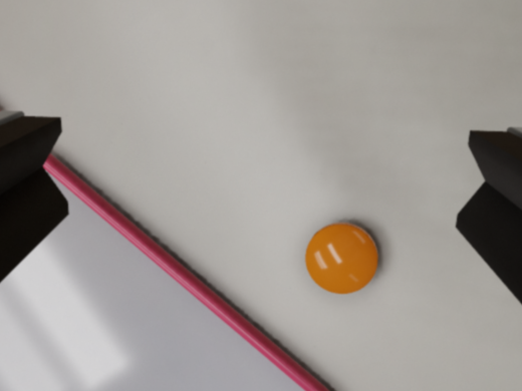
Could you tell me the width of the small orange magnet?
Answer: approx. 3.0 cm
distance camera the small orange magnet
Answer: approx. 24.1 cm
